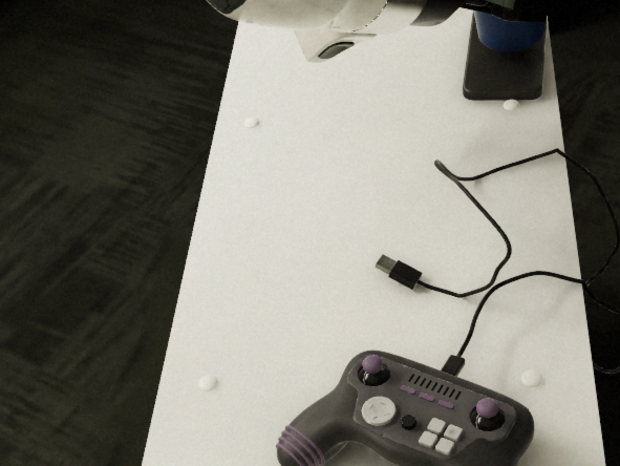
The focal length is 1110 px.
(1) From this vantage point, how far off is the black usb cable at [390, 267]?
Solution: 81.2 centimetres
(2) Tell me if the surface at [357, 19] is beyond 40 centimetres from the camera. Reply YES or NO.
Solution: YES
(3) which one is more distant the surface at [453, 290] or the surface at [336, 87]
Solution: the surface at [336, 87]
(4) Along the viewing direction, how far away is the game controller at [488, 429]?
Solution: 66.3 centimetres
(5) Please compare the surface at [296, 346] and the surface at [278, 122] and say which is nearer to the camera.
Solution: the surface at [296, 346]
